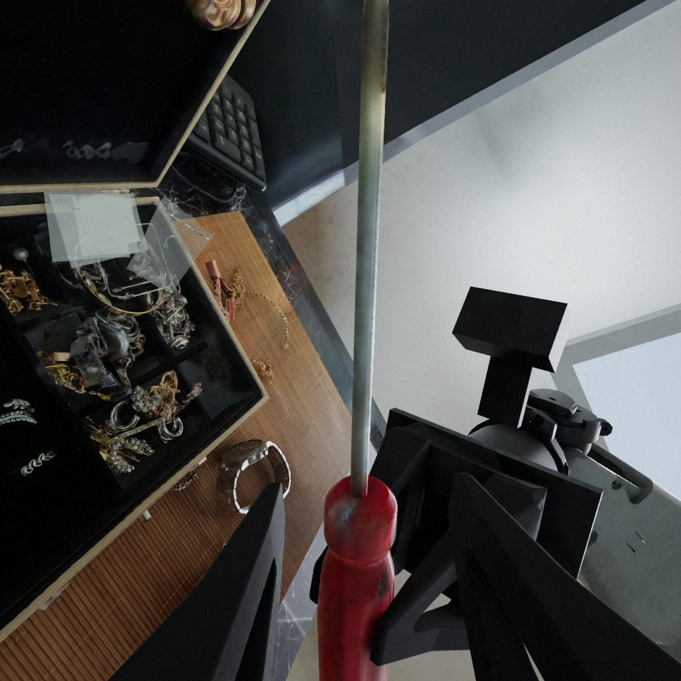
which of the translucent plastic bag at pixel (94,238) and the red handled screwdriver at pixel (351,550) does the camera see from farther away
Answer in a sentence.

Comparing how far the translucent plastic bag at pixel (94,238) and the red handled screwdriver at pixel (351,550) are from the camera, the farther is the translucent plastic bag.

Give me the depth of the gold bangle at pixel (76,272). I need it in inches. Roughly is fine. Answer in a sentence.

The gold bangle at pixel (76,272) has a depth from the camera of 11 inches.

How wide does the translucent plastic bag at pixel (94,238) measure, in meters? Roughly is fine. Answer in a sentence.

The width across the translucent plastic bag at pixel (94,238) works out to 0.05 meters.

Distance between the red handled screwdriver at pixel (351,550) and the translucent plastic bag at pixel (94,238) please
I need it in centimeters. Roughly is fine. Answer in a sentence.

Measured in 3D, the distance from the red handled screwdriver at pixel (351,550) to the translucent plastic bag at pixel (94,238) is 25 centimeters.

